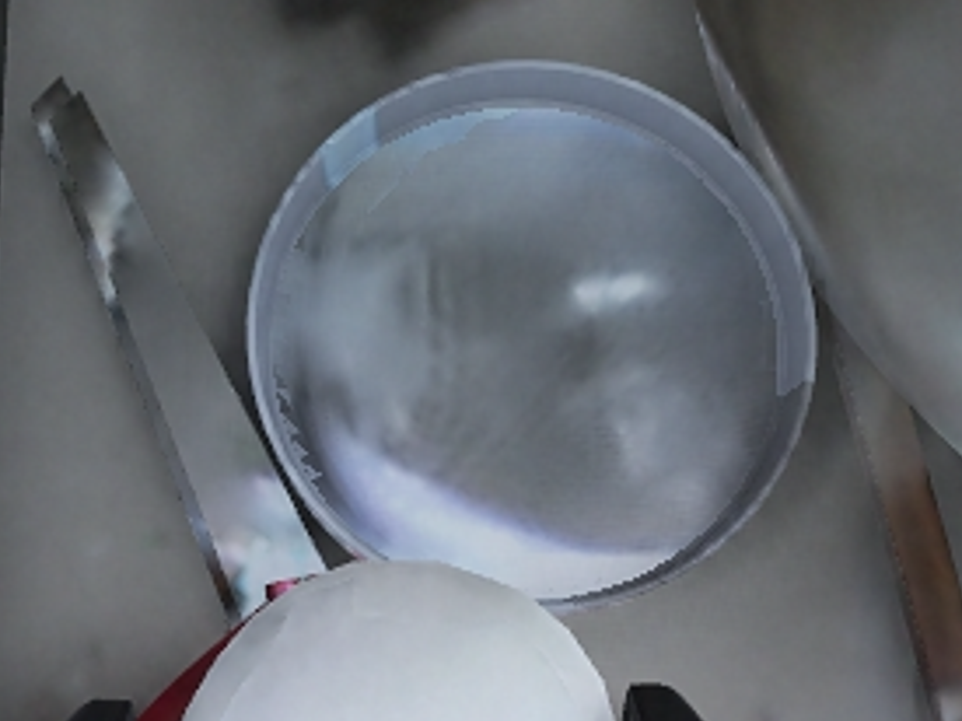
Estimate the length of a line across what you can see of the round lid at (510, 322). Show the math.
Real size ≈ 7.1 cm
Edge pixels: (259, 246), (807, 413)
Apparent size = √((807 - 259)² + (413 - 246)²) = 573 px
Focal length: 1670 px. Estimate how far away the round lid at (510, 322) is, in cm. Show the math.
Distance = focal length × real size / apparent size = 1670 × 7.1 / 573 = 20.7 cm
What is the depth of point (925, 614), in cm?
20.5
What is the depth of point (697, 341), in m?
0.216
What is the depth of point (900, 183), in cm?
18.3
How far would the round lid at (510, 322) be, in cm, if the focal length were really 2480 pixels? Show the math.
Distance = focal length × real size / apparent size = 2480 × 7.1 / 573 = 30.7 cm
